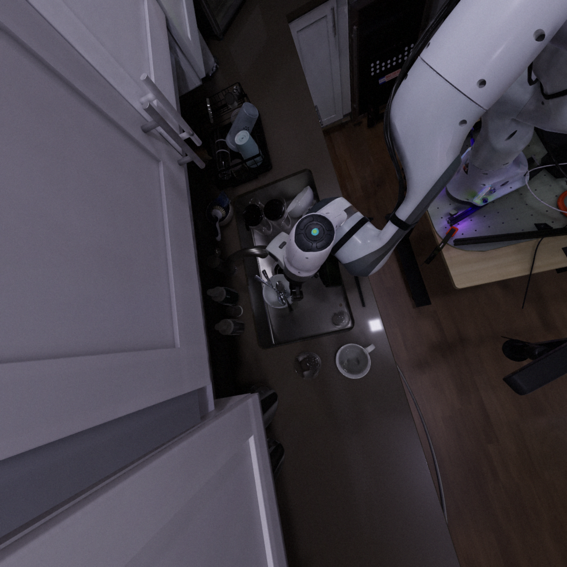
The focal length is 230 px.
Between the surface at 461,330 and the white cup near 349,363, the greater distance from the camera belongs to the surface at 461,330.
A straight line from the white cup near 349,363 to the black dish rack near 229,167 would be 36.7 inches long.
Seen from the camera, the black dish rack near 229,167 lies at a depth of 40.2 inches.
Measured from the camera, the faucet spout near 226,268 is 37.5 inches away.
The surface at 352,119 sits 79.0 inches from the camera.
